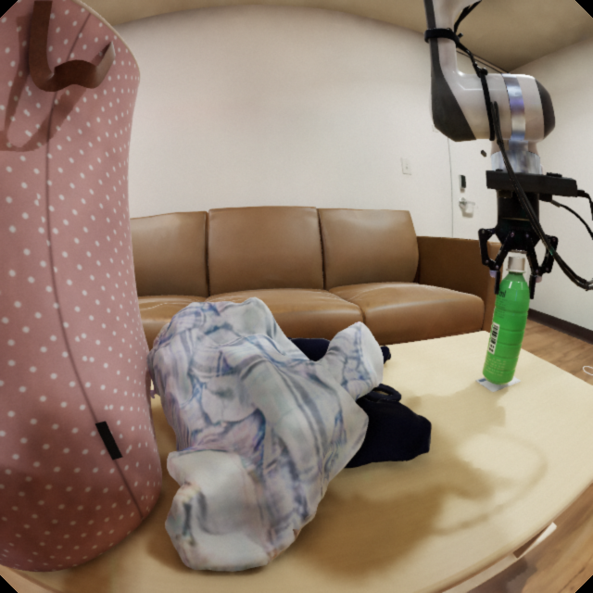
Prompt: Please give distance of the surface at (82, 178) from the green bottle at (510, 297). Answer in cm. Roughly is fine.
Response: 54cm

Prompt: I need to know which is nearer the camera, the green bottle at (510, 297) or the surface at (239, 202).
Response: the green bottle at (510, 297)

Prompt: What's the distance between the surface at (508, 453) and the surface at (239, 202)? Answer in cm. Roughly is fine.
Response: 158cm

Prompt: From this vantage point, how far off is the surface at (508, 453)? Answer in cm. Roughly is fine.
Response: 24cm

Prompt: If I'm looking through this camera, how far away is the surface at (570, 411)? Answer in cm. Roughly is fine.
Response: 26cm

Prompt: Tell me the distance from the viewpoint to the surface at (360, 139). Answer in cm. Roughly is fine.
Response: 153cm

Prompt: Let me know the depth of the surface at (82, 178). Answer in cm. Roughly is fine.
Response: 17cm

